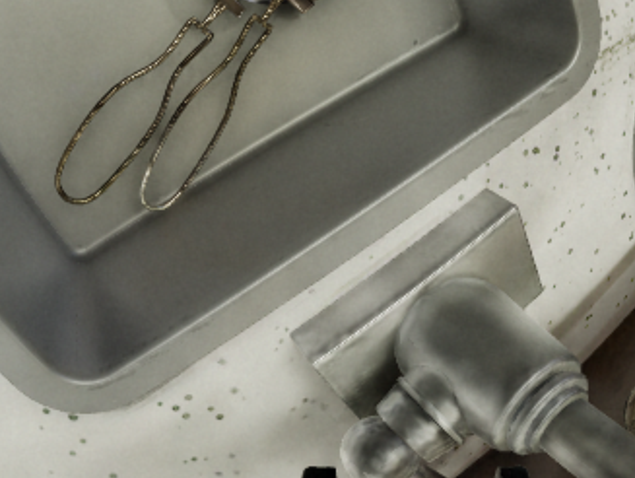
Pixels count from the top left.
Q: Depth reading at the tap lever at (x=373, y=455), in m?
A: The range from the camera to the tap lever at (x=373, y=455) is 0.154 metres.
Q: Depth reading at the spot at (x=109, y=440), in m?
A: The range from the camera to the spot at (x=109, y=440) is 0.174 metres.
Q: Depth reading at the spot at (x=397, y=251), in m?
A: The range from the camera to the spot at (x=397, y=251) is 0.187 metres.
Q: Depth reading at the spot at (x=66, y=148), in m?
A: The range from the camera to the spot at (x=66, y=148) is 0.187 metres.
Q: Depth reading at the faucet at (x=375, y=341), in m?
A: The range from the camera to the faucet at (x=375, y=341) is 0.176 metres.
Q: Depth reading at the spot at (x=513, y=428), in m?
A: The range from the camera to the spot at (x=513, y=428) is 0.137 metres.
